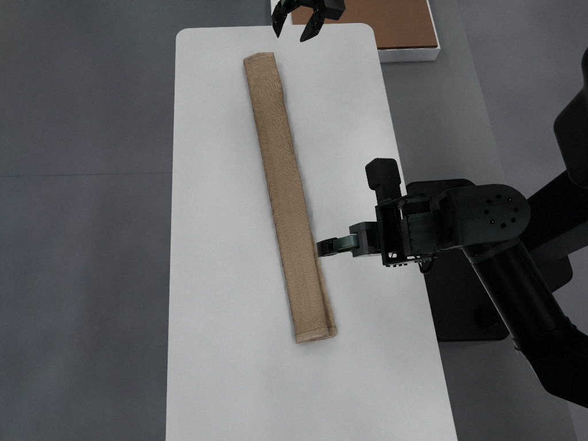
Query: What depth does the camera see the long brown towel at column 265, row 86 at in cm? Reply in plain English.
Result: About 113.8 centimeters from the camera.
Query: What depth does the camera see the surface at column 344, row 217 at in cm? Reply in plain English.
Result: About 102.6 centimeters from the camera.
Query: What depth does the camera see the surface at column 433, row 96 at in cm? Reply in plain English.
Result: About 213.8 centimeters from the camera.
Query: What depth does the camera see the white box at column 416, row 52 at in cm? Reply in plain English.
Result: About 215.4 centimeters from the camera.
